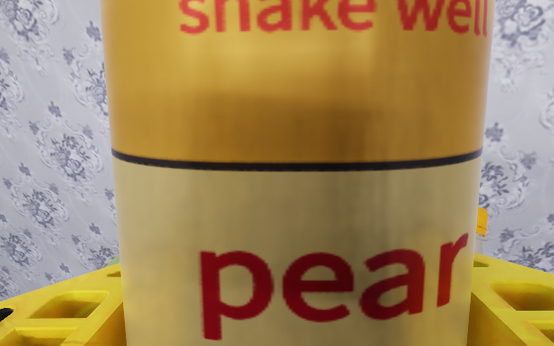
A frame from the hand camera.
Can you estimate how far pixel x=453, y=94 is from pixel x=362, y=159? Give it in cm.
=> 1.4 cm
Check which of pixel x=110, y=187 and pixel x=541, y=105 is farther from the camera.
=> Pixel x=110, y=187
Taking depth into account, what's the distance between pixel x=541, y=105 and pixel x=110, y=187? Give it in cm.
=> 35.0 cm
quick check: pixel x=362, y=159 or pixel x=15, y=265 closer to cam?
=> Pixel x=362, y=159
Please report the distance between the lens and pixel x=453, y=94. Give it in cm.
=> 4.7 cm
